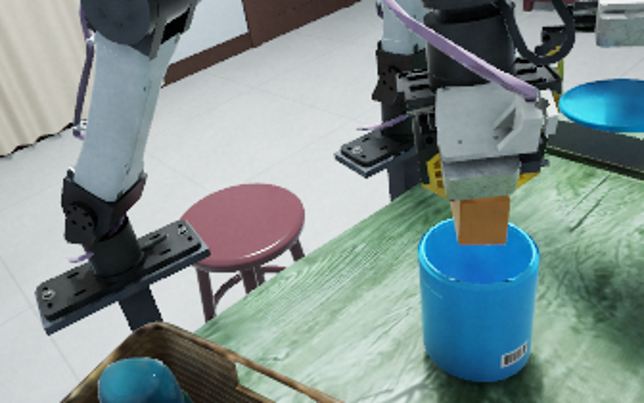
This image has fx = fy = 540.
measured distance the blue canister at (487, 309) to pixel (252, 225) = 85.9 centimeters
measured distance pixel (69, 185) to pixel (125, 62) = 18.1 centimeters
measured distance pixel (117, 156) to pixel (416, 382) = 35.4 centimeters
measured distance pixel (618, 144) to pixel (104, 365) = 68.4 centimeters
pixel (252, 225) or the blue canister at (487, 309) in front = the blue canister at (487, 309)
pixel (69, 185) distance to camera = 55.0 centimeters
